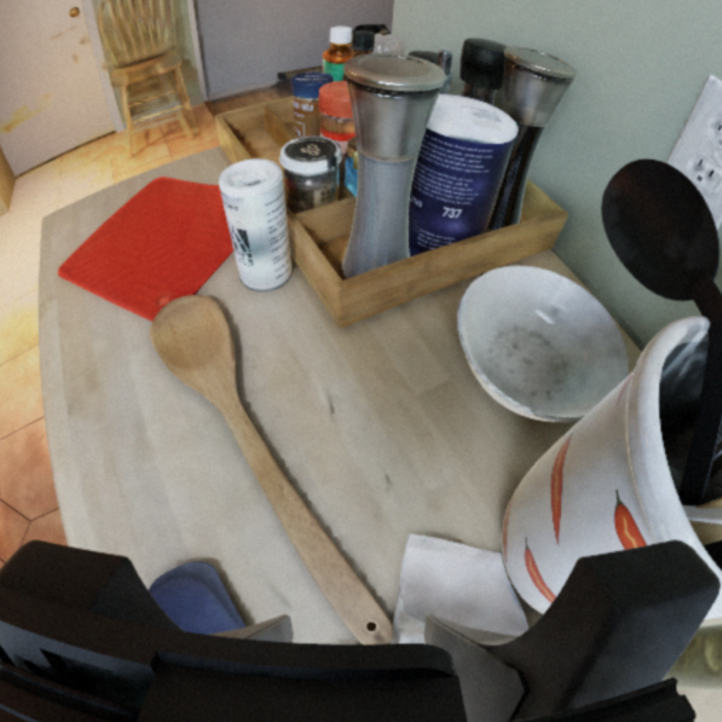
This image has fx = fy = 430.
Q: Is the separation between the wooden tray near (x=487, y=251) and the camera under 30 inches?
(a) No (b) Yes
A: b
Q: What's the camera's distance to the black spoon near (x=679, y=254)?
(a) 12 inches (b) 19 inches (c) 7 inches (d) 32 inches
A: c
Q: how far is it the white bowl near (x=548, y=368) to the wooden cooking spoon near (x=198, y=363)
(a) 5 inches (b) 11 inches (c) 1 inch (d) 2 inches
A: b
Q: In this photo, does the surface at (x=631, y=406) lie less than 3 inches from the point the shot was taken from?
(a) No (b) Yes
A: a
Q: How far is the wooden cooking spoon near (x=198, y=363) from me, looking through this camera?
(a) 13 inches (b) 19 inches (c) 8 inches
A: a
Q: Say whether the white bowl near (x=548, y=368) is located less than 6.3 inches from the camera that shot this.
(a) Yes (b) No
A: b
Q: Is the camera more than 30 inches away from the surface at (x=460, y=165)?
(a) No (b) Yes
A: a
